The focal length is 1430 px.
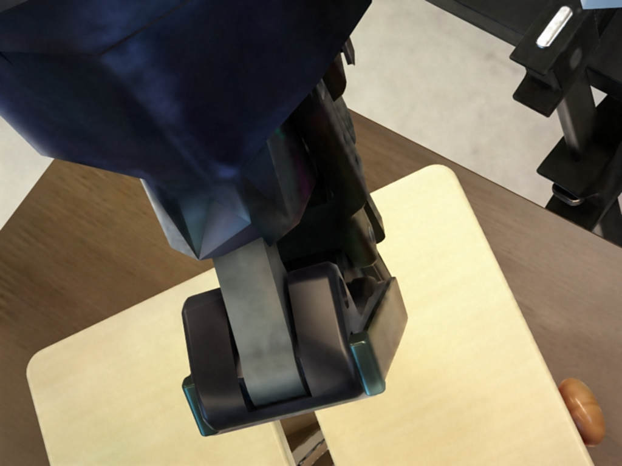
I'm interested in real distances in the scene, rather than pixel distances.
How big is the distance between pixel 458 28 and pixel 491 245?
36.71 inches

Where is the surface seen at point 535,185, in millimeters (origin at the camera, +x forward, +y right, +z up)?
(1357, 212, 45)

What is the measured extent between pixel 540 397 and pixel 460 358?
26 millimetres

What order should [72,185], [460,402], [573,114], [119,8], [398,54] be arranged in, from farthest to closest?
[398,54]
[72,185]
[573,114]
[460,402]
[119,8]

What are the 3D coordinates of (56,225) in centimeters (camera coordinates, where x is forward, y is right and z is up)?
(61.9, -11.0, 0.3)

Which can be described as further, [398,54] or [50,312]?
[398,54]

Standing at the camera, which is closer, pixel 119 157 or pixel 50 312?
pixel 119 157

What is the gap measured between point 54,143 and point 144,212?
0.391m

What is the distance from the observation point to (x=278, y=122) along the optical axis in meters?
0.220

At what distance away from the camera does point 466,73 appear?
143.2cm

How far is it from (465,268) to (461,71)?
1025 mm

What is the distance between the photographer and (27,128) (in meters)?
0.217

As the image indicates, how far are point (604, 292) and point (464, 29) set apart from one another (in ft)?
3.126

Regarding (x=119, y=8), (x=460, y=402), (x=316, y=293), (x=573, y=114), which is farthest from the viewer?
(x=573, y=114)

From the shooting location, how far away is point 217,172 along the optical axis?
22.2 centimetres

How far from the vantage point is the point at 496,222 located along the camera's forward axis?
556 mm

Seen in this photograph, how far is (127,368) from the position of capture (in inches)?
17.71

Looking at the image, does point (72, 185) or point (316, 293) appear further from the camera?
point (72, 185)

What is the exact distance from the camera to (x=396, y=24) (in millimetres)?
1482

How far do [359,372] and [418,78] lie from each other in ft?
4.028

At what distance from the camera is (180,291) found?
17.94 inches

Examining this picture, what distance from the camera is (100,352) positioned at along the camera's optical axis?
1.493 ft

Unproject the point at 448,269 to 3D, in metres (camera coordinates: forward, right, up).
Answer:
(0.431, 0.041, -0.011)
